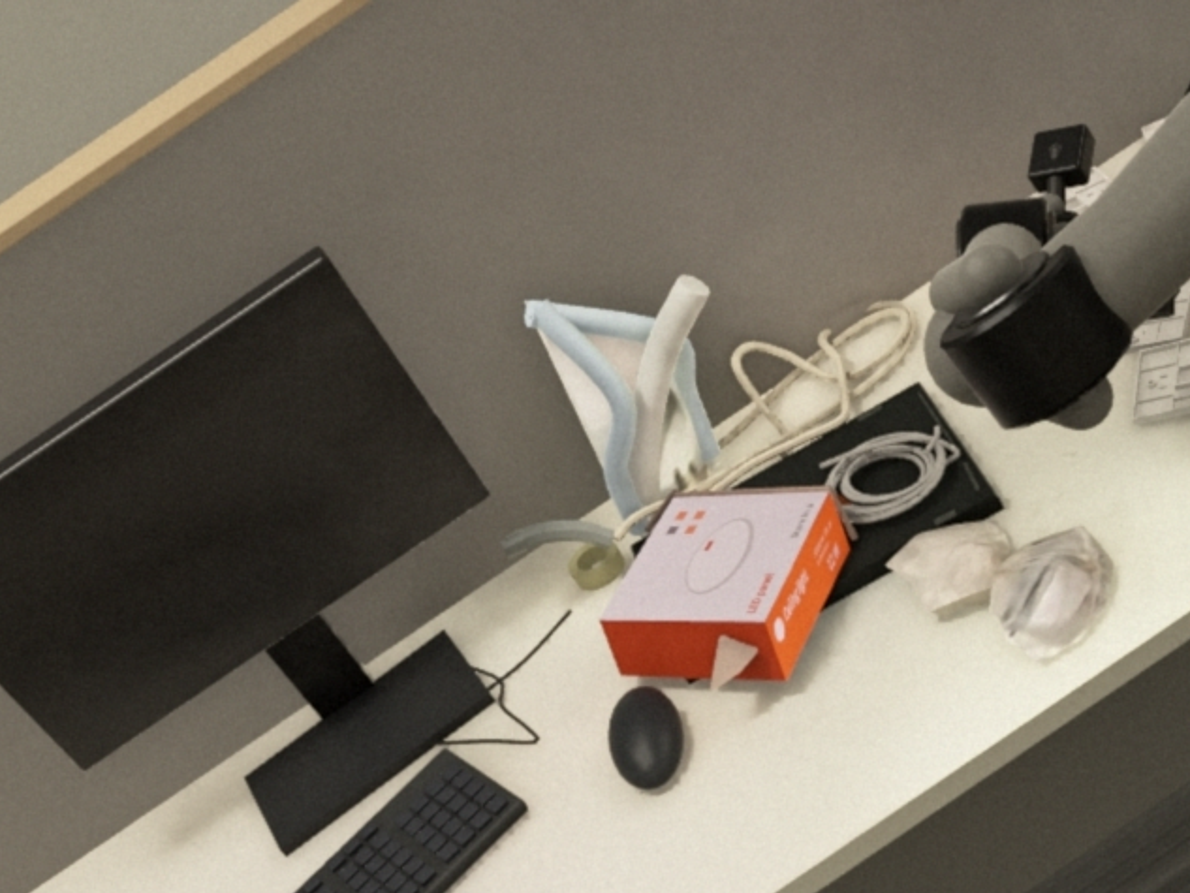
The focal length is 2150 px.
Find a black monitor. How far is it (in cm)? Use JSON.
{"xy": [119, 611], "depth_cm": 184.1}
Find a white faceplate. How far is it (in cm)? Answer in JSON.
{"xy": [1170, 369], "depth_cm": 179.4}
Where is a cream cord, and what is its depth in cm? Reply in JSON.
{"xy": [790, 440], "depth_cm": 193.7}
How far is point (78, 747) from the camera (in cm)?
189.5
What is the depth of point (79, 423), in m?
1.74
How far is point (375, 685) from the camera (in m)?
2.00
